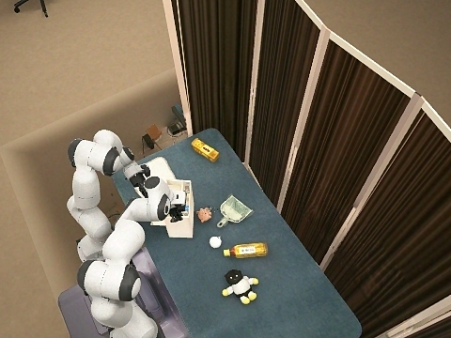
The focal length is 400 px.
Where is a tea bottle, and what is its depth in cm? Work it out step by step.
Position in the image: (241, 251)
Endpoints: (229, 252), (267, 248)
Size in the image = √((267 - 229)² + (252 - 248)²) = 38 px
Actual size ≈ 18.9 cm
Distance from the camera = focal length × actual size / size in the image = 400 × 18.9 / 38 = 198.9 cm
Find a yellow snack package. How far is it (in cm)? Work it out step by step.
Position in the image: (210, 154)
Endpoints: (192, 141), (217, 158)
Size in the image = √((217 - 192)² + (158 - 141)²) = 30 px
Actual size ≈ 18.6 cm
Distance from the camera = focal length × actual size / size in the image = 400 × 18.6 / 30 = 248.0 cm
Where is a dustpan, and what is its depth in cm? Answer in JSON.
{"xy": [230, 207], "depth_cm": 218.0}
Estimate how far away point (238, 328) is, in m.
1.871
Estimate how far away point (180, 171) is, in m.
2.347
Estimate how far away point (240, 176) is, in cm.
230.3
